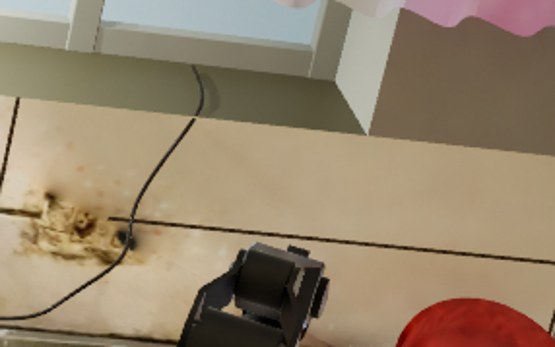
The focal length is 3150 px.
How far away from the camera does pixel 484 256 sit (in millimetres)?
3047

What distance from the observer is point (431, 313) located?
2.972 meters

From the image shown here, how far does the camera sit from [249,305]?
2552 mm

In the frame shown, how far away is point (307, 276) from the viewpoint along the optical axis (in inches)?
99.83

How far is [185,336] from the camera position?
2.324 meters

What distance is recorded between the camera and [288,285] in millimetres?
2375

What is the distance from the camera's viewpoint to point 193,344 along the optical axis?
7.586 feet
